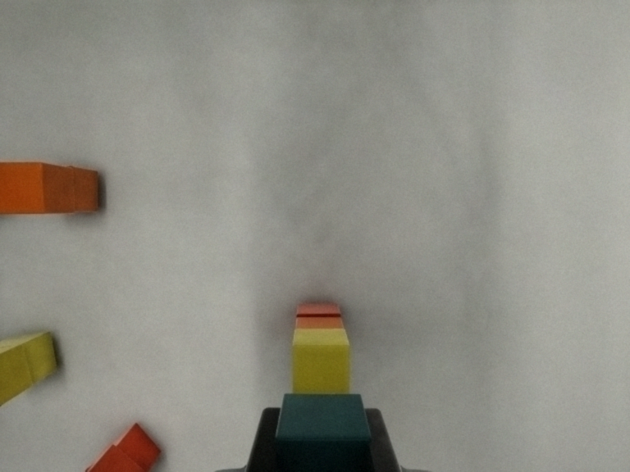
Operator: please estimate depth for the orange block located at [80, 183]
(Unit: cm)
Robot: approximately 22 cm
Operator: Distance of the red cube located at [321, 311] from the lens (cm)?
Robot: approximately 23 cm
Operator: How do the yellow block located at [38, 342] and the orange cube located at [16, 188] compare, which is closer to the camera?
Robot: the orange cube
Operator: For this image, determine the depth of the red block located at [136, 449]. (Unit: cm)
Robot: approximately 24 cm
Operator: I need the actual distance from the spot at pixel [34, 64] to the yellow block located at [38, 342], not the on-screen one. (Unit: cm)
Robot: approximately 17 cm
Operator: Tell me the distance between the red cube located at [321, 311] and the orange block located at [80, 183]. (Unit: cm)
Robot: approximately 16 cm
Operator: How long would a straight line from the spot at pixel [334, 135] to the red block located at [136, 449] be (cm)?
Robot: approximately 23 cm
